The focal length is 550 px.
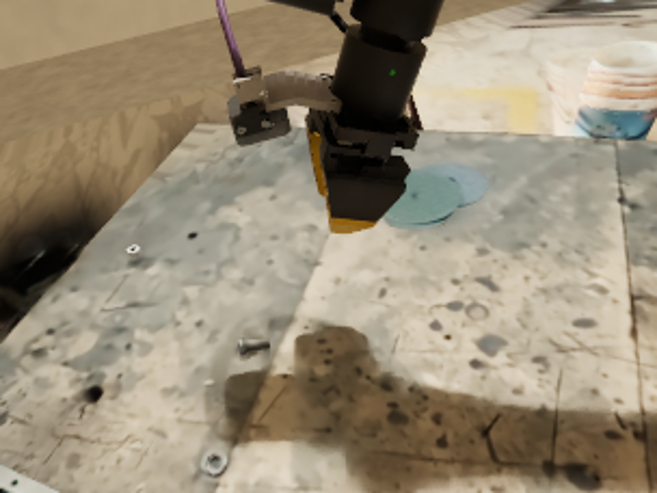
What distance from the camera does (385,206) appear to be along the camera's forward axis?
0.42 m

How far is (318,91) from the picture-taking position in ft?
1.31

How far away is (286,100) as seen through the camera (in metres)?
0.38

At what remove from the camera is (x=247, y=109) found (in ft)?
1.25

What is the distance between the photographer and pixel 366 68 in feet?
1.25

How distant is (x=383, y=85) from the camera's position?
38.6 centimetres

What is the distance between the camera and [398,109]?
0.40 metres
